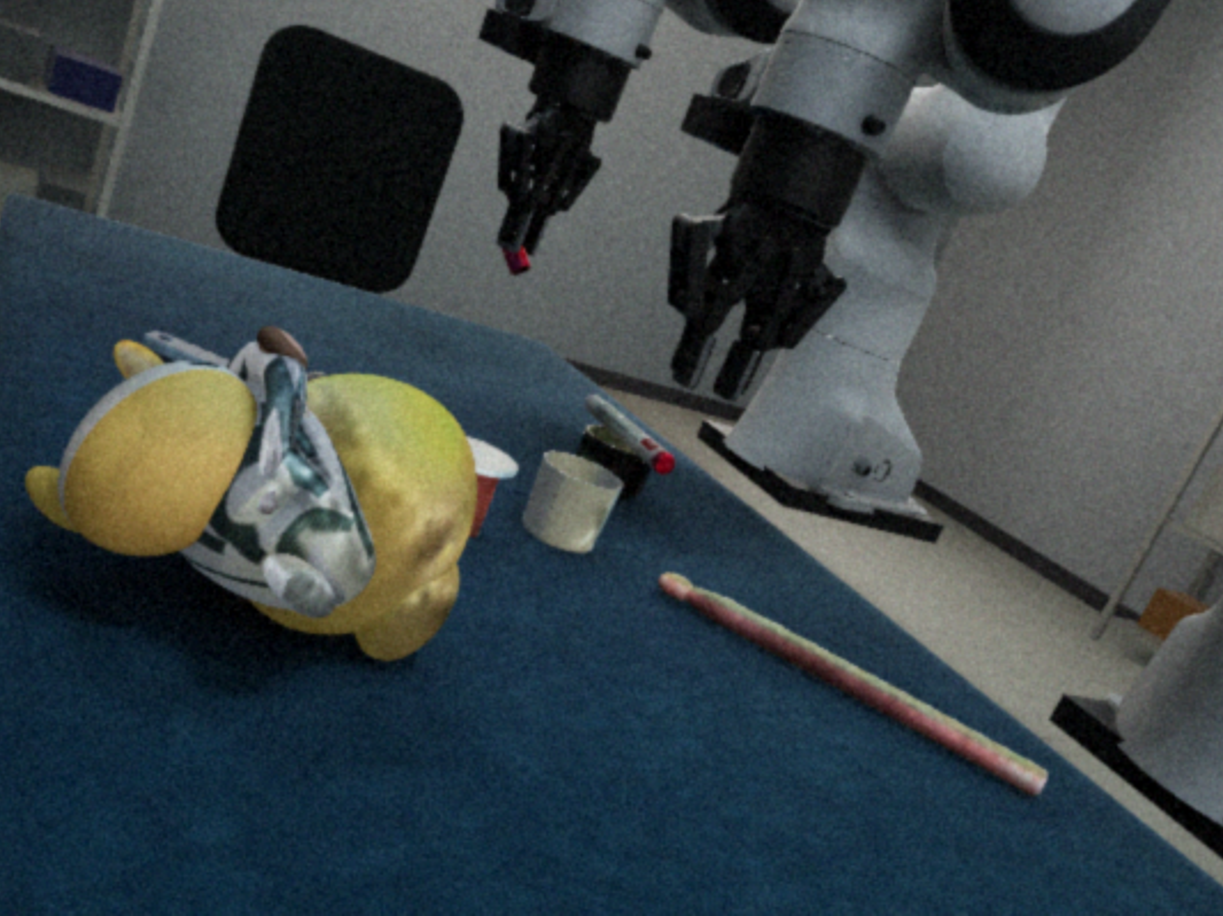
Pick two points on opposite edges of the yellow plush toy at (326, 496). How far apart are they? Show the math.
Real size ~ 15.0 cm
Opposite edges: (99, 399), (461, 554)
Size in pixels = sqrt((461 - 99)**2 + (554 - 399)**2) = 394 px
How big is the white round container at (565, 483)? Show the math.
Real size ~ 5.0 cm
Opposite edges: (532, 489), (607, 515)
Size in pixels = sqrt((607 - 532)**2 + (515 - 489)**2) = 79 px
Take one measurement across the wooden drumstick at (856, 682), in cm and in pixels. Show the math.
Real size ~ 23.6 cm
Opposite edges: (661, 575), (1043, 785)
Size in pixels = sqrt((1043 - 661)**2 + (785 - 575)**2) = 436 px
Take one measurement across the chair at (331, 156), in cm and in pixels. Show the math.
Real size ~ 42.4 cm
Opposite edges: (238, 130), (440, 188)
Size in pixels = sqrt((440 - 238)**2 + (188 - 130)**2) = 210 px
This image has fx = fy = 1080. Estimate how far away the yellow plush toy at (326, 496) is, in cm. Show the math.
Depth = focal length * real size / size in pixels = 1080 * 15.0 / 394 = 41.1 cm
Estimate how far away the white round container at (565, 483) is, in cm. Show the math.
Depth = focal length * real size / size in pixels = 1080 * 5.0 / 79 = 68.4 cm
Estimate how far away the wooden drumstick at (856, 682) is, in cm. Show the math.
Depth = focal length * real size / size in pixels = 1080 * 23.6 / 436 = 58.5 cm
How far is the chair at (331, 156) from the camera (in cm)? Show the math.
Depth = focal length * real size / size in pixels = 1080 * 42.4 / 210 = 218.1 cm
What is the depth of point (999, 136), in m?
0.886
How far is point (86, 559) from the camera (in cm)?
44.9
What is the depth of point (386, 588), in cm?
42.6
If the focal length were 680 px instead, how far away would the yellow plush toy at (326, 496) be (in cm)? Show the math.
Depth = focal length * real size / size in pixels = 680 * 15.0 / 394 = 25.9 cm
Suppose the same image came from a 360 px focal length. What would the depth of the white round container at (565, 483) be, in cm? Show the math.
Depth = focal length * real size / size in pixels = 360 * 5.0 / 79 = 22.8 cm
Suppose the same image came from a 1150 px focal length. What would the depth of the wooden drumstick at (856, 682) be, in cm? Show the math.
Depth = focal length * real size / size in pixels = 1150 * 23.6 / 436 = 62.2 cm
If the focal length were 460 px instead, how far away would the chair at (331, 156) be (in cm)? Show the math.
Depth = focal length * real size / size in pixels = 460 * 42.4 / 210 = 92.9 cm
